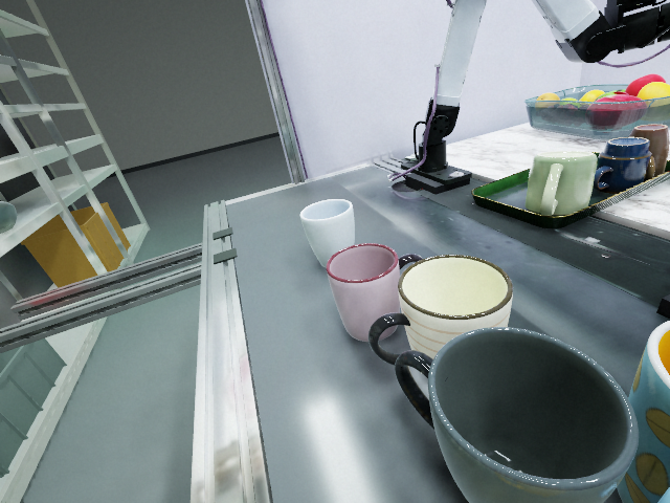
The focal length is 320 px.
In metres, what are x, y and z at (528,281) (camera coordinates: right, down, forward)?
(0.237, 0.037, 0.395)

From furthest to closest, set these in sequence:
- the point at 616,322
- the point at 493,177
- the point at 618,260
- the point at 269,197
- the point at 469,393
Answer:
the point at 269,197 > the point at 493,177 > the point at 618,260 > the point at 616,322 > the point at 469,393

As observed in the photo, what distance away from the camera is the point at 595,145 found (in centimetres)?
78.1

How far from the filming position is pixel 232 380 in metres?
0.345

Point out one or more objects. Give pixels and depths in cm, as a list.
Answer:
- dark grey mug (525,444): 22.3 cm
- dark green tray (507,189): 63.9 cm
- green mug (574,171): 46.2 cm
- white mug (324,238): 46.0 cm

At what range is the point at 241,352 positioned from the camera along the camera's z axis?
1.246ft

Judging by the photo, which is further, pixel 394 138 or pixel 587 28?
pixel 394 138

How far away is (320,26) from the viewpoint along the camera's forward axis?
83.5 centimetres

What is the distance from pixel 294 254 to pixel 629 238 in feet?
1.603

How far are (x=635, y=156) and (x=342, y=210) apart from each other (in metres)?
0.470

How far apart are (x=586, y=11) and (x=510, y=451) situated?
713 millimetres

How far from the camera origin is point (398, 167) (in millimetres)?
947

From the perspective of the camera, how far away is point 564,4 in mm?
558

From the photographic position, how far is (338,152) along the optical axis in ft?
3.209

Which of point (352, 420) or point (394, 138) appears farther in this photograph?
point (394, 138)

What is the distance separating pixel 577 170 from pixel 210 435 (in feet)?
1.873

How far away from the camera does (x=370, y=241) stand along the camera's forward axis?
0.560 m

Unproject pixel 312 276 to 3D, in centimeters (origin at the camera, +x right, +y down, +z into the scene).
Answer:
(-3.5, 3.8, 49.6)
